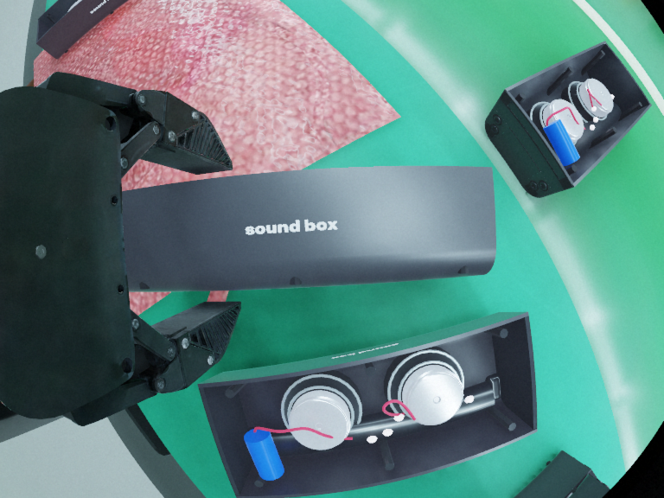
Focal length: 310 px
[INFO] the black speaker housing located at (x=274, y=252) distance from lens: 15 centimeters.
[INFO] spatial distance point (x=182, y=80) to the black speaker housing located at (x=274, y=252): 24 centimeters.
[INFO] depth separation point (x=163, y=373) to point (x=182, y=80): 16 centimeters.
